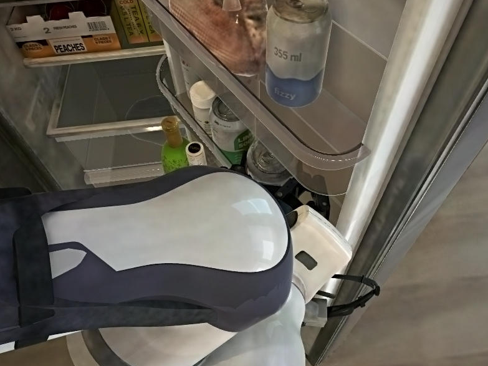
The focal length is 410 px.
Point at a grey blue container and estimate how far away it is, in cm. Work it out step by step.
Pixel: (299, 80)
Edge pixels: (266, 47), (327, 48)
Span in the image = sqrt((327 - 266)^2 + (48 - 47)^2) = 61 px
Actual span ≈ 6.3 cm
Depth = focal length * actual span / span in the image = 410 * 6.3 / 61 = 42.3 cm
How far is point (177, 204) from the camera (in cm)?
21.4
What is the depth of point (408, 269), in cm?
143.6
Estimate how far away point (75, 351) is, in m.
0.26
